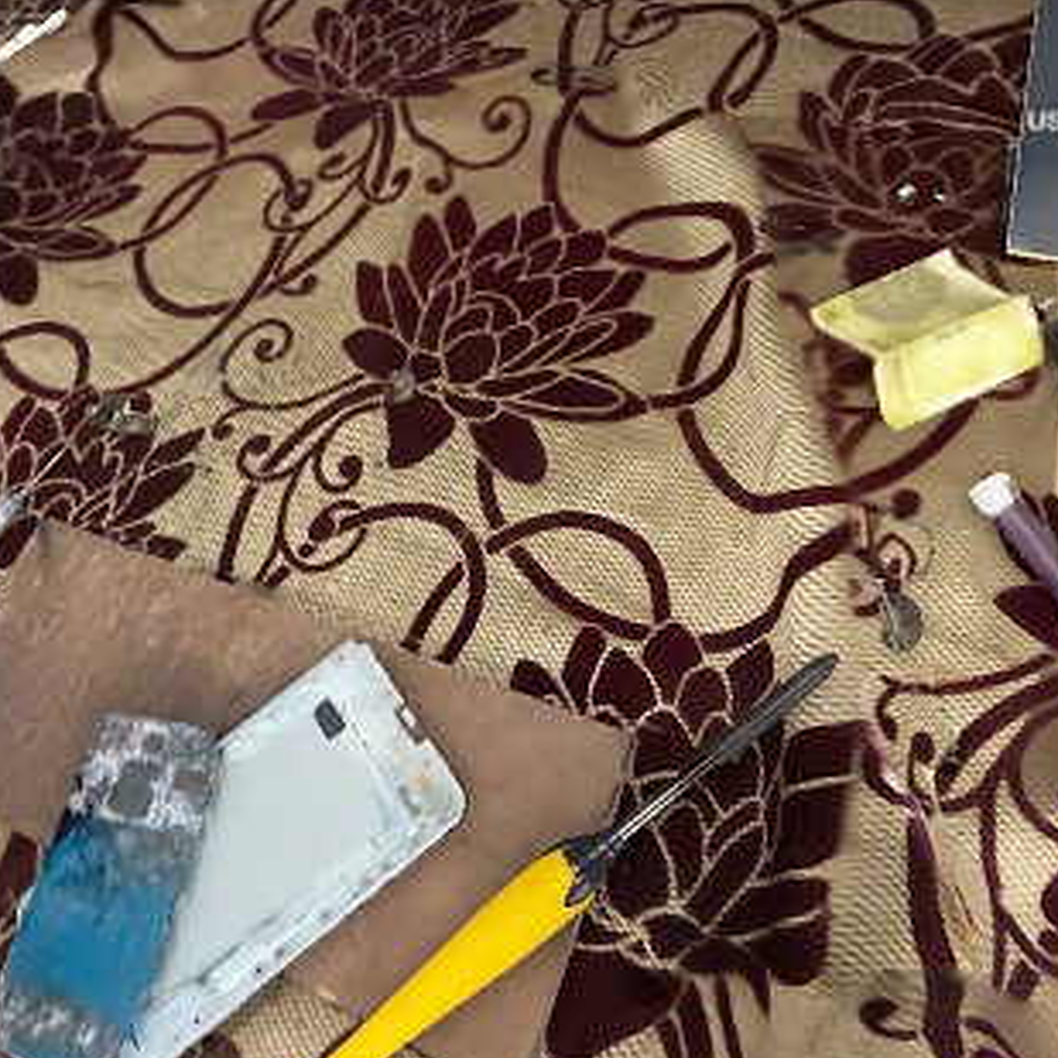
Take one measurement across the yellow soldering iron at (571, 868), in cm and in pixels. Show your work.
Real size: about 2.0 cm
Edges: (551, 846), (595, 895)
Apparent size = sqrt((595 - 551)^2 + (895 - 846)^2) = 66 px
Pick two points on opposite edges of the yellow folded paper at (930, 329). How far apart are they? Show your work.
Real size: about 6.4 cm
Edges: (901, 267), (963, 400)
Apparent size = sqrt((963 - 901)^2 + (400 - 267)^2) = 147 px
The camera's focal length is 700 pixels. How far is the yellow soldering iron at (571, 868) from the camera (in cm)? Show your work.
Depth = focal length * real size / apparent size = 700 * 2.0 / 66 = 21.2 cm
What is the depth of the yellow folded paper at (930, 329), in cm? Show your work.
Depth = focal length * real size / apparent size = 700 * 6.4 / 147 = 30.5 cm
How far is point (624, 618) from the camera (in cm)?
28.2
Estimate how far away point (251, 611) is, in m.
0.29
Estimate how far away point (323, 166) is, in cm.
40.2
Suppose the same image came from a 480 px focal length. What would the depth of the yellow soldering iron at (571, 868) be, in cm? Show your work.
Depth = focal length * real size / apparent size = 480 * 2.0 / 66 = 14.5 cm
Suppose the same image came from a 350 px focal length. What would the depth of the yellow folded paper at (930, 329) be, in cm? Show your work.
Depth = focal length * real size / apparent size = 350 * 6.4 / 147 = 15.2 cm
